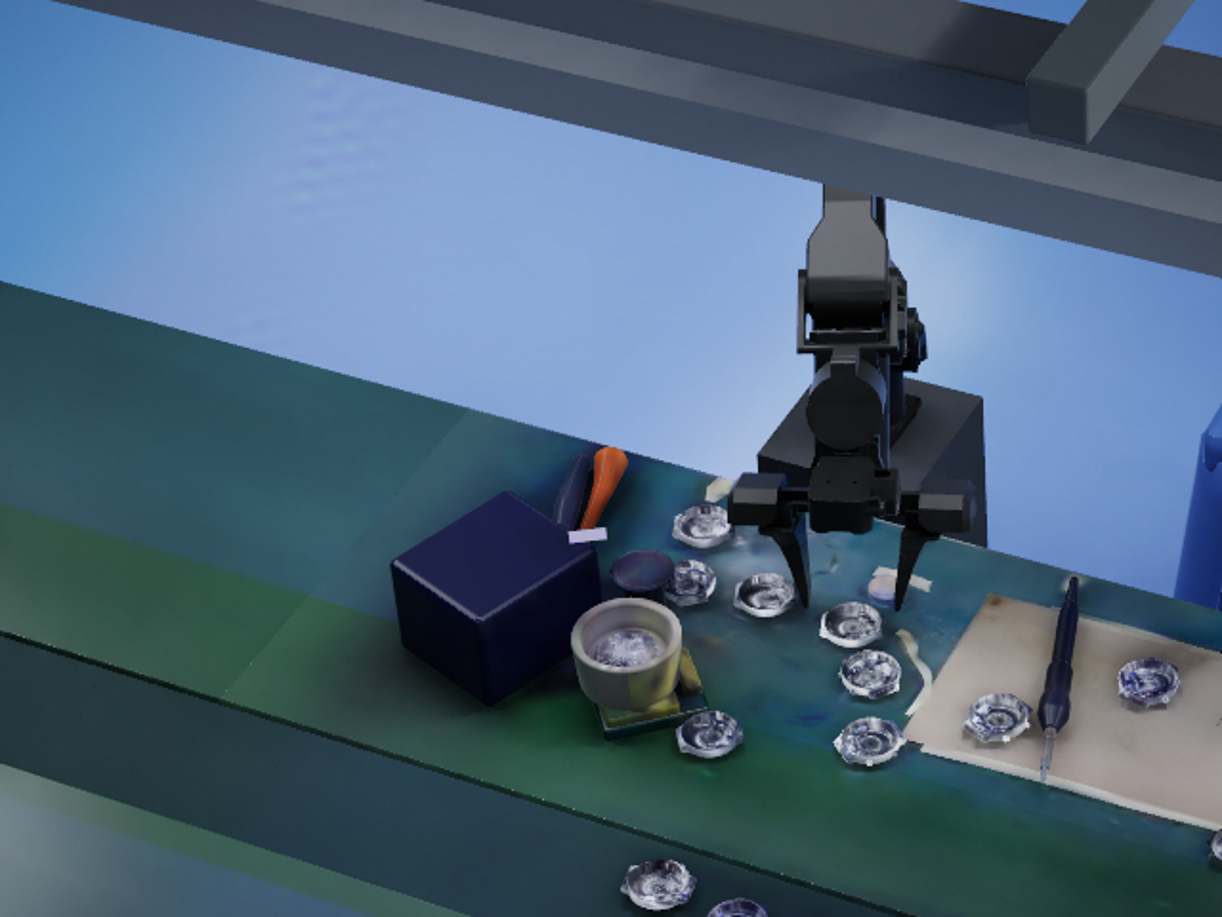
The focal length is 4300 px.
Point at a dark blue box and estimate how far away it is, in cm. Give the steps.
Location: (455, 612)
Edges: (411, 653), (605, 529)
Span in the image = sqrt((605 - 411)**2 + (653 - 529)**2) = 230 px
Physical span ~ 18.2 cm
Depth = focal length * physical span / span in the image = 4300 * 18.2 / 230 = 340.3 cm
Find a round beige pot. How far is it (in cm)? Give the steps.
Location: (625, 650)
Edges: (572, 654), (681, 654)
Span in the image = 681 - 572 = 109 px
Physical span ~ 8.2 cm
Depth = focal length * physical span / span in the image = 4300 * 8.2 / 109 = 323.5 cm
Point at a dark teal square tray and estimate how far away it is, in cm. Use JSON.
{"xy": [694, 702], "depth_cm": 327.9}
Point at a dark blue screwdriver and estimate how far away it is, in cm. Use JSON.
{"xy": [569, 505], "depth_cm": 346.6}
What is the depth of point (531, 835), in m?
3.203
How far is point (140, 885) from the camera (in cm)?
318.9
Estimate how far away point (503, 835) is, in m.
3.205
